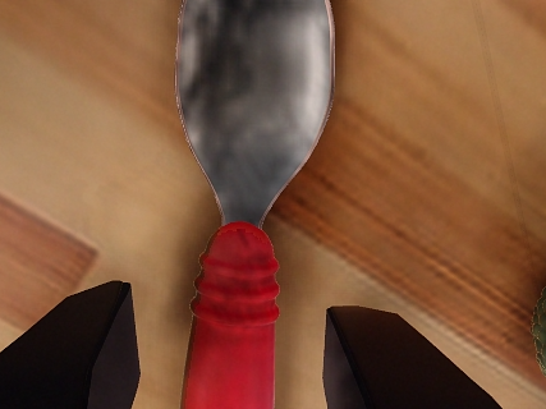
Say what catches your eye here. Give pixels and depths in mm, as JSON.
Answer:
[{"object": "spoon", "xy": [260, 84], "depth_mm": 85}]

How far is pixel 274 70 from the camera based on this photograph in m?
0.084

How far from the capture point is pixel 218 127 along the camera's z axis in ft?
0.285

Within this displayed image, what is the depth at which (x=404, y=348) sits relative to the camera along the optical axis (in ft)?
0.228

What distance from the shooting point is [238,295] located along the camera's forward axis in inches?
3.41

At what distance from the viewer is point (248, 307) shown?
0.288 feet

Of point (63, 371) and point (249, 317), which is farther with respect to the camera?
point (249, 317)

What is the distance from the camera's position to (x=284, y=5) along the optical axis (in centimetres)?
7.8

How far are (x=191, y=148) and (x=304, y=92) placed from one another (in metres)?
0.026

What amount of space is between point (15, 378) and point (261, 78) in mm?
66

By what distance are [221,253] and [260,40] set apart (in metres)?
0.043

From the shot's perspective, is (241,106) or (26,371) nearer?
(26,371)

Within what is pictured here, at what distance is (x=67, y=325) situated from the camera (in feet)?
0.232

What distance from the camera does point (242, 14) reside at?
7.9 centimetres

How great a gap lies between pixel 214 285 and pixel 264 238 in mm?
14

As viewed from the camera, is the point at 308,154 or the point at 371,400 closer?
the point at 371,400

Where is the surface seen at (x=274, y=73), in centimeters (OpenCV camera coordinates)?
(0.0, -2.6, 8.4)

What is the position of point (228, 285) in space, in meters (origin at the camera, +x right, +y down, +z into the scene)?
(-0.009, 0.017, 0.087)
